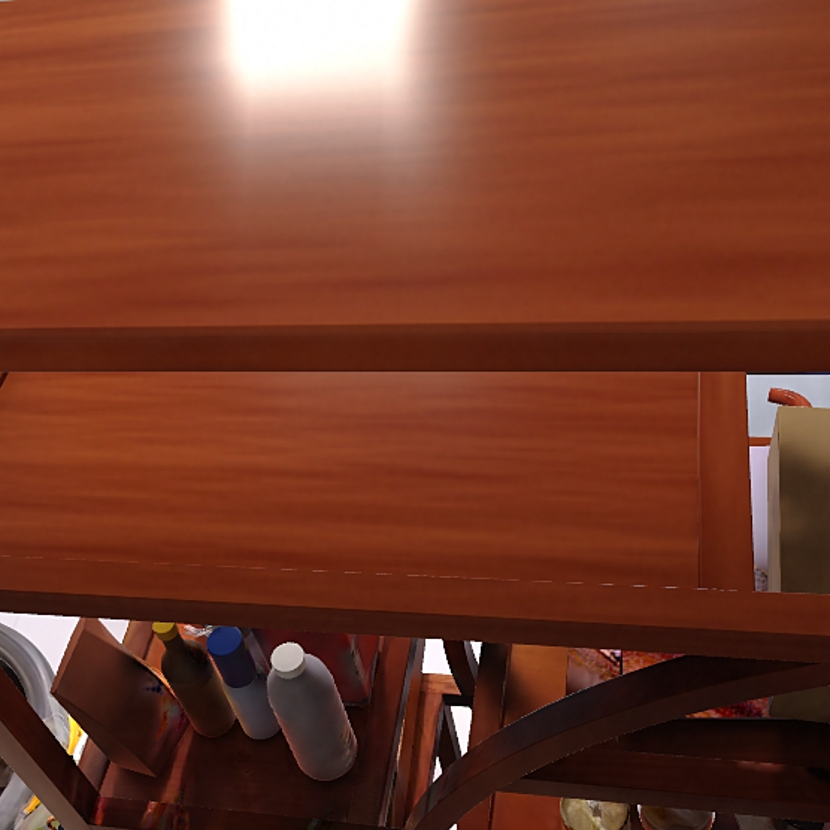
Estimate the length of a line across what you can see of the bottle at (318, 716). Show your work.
Real span ≈ 5.7 cm
Endpoints: (283, 731), (343, 707)
Span in pixels = √((343 − 283)² + (731 − 707)²) = 65 px
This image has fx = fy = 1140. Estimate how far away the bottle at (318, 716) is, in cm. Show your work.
Depth = focal length × real span ÷ span in pixels = 1140 × 5.7 ÷ 65 = 100.0 cm
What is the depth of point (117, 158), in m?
0.657
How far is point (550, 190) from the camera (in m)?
0.563
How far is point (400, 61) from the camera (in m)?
0.670
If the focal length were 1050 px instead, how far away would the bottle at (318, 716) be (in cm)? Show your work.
Depth = focal length × real span ÷ span in pixels = 1050 × 5.7 ÷ 65 = 92.1 cm
